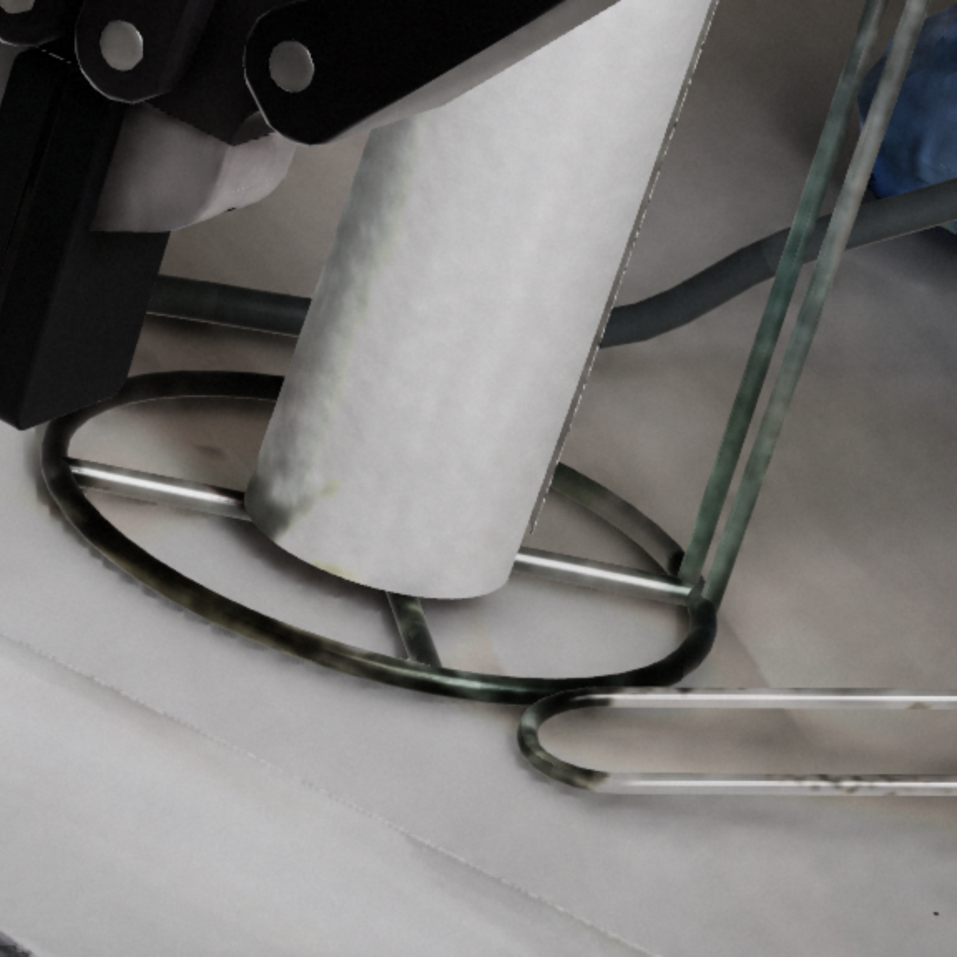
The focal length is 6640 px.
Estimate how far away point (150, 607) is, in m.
1.142
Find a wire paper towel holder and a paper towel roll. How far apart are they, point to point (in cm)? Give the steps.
Wire paper towel holder: at (691, 560), depth ≈ 119.9 cm
Paper towel roll: at (474, 269), depth ≈ 113.8 cm
Gap in the image plane ≈ 6.6 cm
Depth gap = 119.9 - 113.8 = 6.1 cm
Total distance = sqrt(gap in the image plane^2 + depth gap^2) = sqrt(6.6^2 + 6.1^2) = 9.0 cm
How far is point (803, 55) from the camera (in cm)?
152.9
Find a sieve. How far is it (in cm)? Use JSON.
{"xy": [809, 696], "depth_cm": 114.1}
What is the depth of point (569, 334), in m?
1.150
